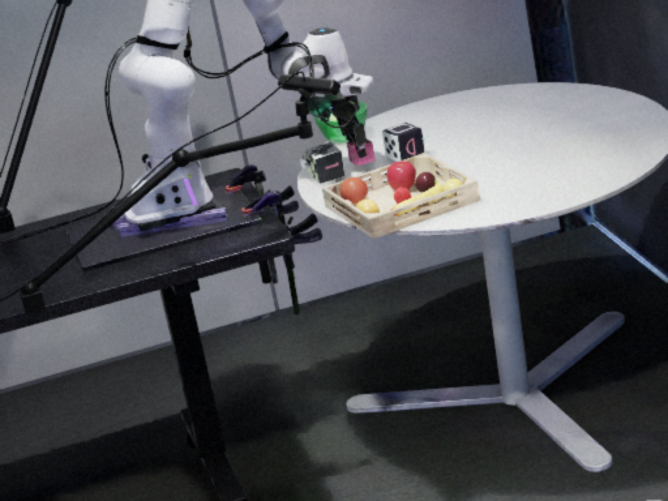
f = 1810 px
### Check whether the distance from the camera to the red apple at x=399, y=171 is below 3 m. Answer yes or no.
no

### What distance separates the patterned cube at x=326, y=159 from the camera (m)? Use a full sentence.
The patterned cube at x=326, y=159 sits 4.72 m from the camera.

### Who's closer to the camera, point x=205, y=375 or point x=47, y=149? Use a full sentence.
Checking point x=205, y=375 against point x=47, y=149, the one with less depth is point x=205, y=375.

